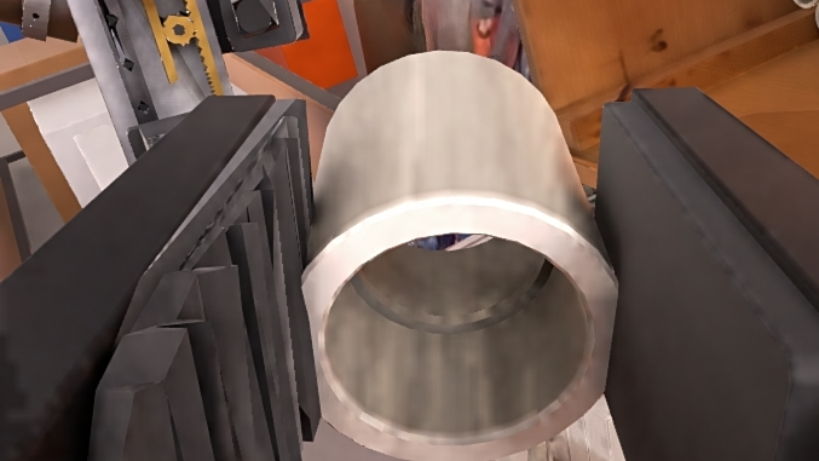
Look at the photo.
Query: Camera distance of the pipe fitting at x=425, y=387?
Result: roughly 8.6 centimeters
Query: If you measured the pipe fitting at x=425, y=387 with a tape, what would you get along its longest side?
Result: roughly 4.7 centimeters
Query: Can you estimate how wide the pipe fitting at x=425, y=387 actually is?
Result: roughly 2.7 centimeters
